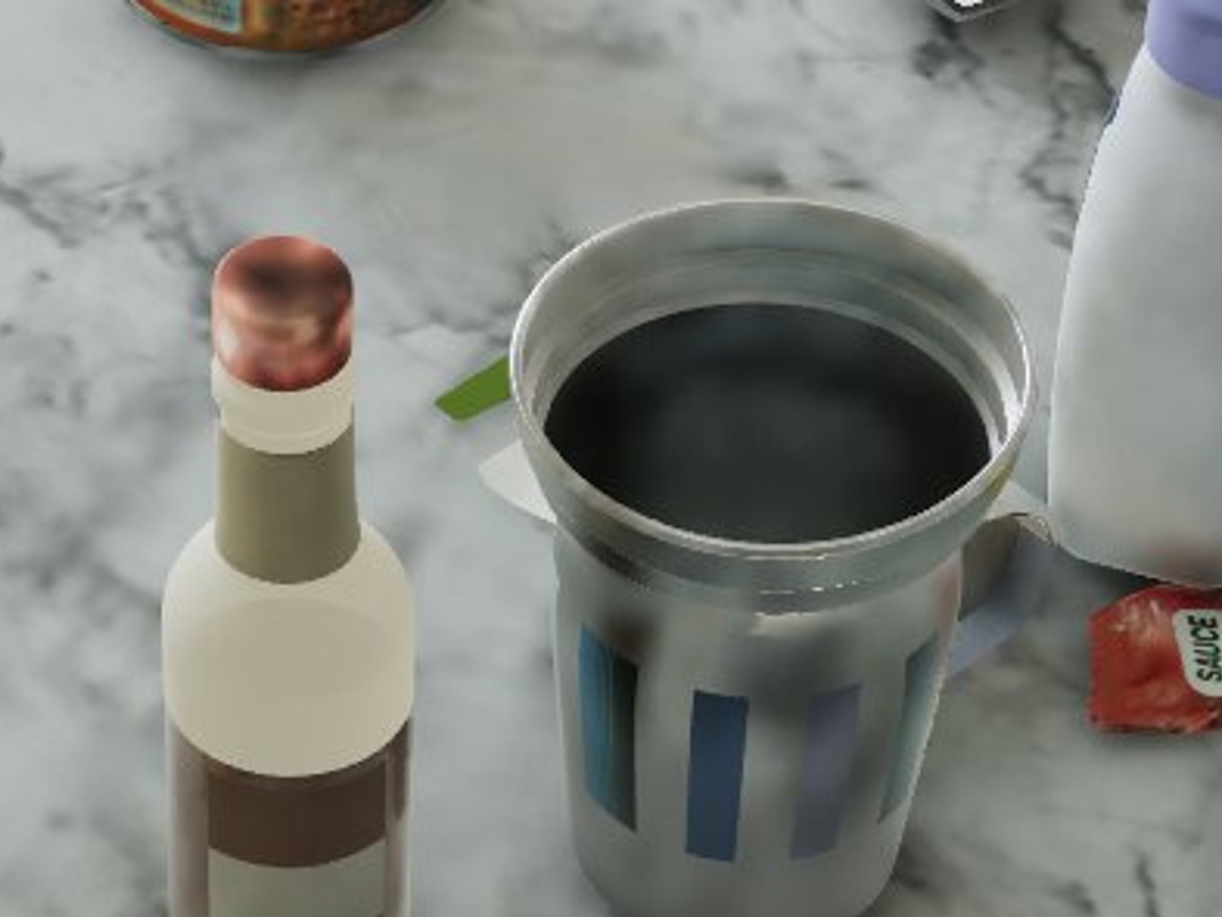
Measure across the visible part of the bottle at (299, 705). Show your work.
Real span ≈ 4.4 cm
Endpoints: (165, 705), (413, 705)
Span in pixels = 413 − 165 = 248 px
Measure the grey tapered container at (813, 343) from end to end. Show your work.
Real span ≈ 14.2 cm
Endpoints: (608, 903), (827, 199)
Span in pixels = √((827 − 608)² + (903 − 199)²) = 737 px
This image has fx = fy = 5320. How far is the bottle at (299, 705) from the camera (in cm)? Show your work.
Depth = focal length × real span / span in pixels = 5320 × 4.4 / 248 = 94.4 cm
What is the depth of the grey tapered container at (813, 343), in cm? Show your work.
Depth = focal length × real span / span in pixels = 5320 × 14.2 / 737 = 102.5 cm
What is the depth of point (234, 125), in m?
1.20
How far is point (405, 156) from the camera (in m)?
1.19
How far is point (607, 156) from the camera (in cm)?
119.2
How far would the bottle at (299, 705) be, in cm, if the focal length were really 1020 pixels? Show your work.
Depth = focal length × real span / span in pixels = 1020 × 4.4 / 248 = 18.1 cm
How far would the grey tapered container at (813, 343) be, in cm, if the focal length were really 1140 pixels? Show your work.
Depth = focal length × real span / span in pixels = 1140 × 14.2 / 737 = 22.0 cm
